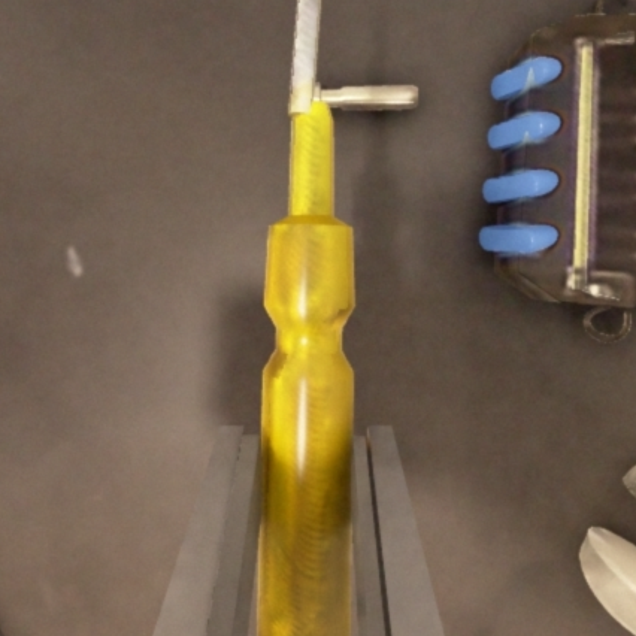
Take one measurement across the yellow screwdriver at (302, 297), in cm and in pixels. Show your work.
Actual size ≈ 1.6 cm
Endpoints: (264, 297), (355, 299)
Size in pixels = √((355 - 264)² + (299 - 297)²) = 91 px
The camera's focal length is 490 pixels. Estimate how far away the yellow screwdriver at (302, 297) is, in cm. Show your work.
Depth = focal length × actual size / size in pixels = 490 × 1.6 / 91 = 8.6 cm
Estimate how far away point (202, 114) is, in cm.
17.3
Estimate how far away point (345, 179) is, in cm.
16.8
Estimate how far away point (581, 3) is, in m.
0.16
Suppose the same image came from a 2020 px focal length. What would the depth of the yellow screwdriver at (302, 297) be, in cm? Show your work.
Depth = focal length × actual size / size in pixels = 2020 × 1.6 / 91 = 35.5 cm
